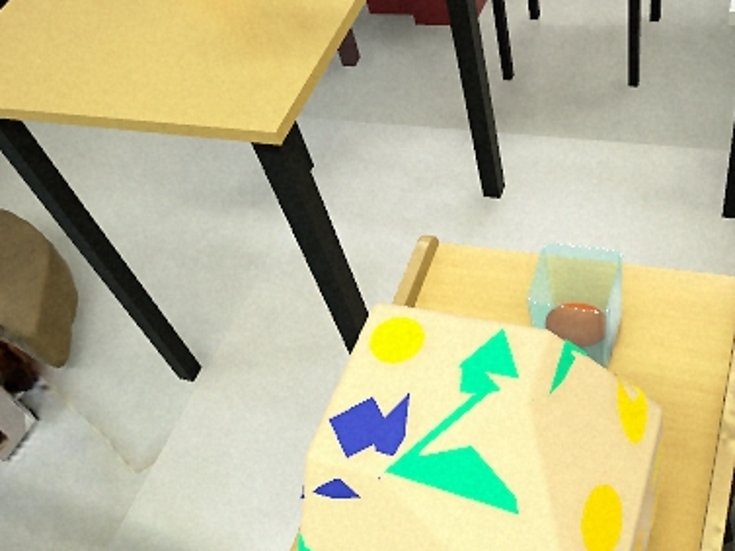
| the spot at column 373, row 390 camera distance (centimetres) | 49.2 |
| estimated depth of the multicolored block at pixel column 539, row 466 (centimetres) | 45.3 |
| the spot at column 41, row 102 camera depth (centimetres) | 126.5 |
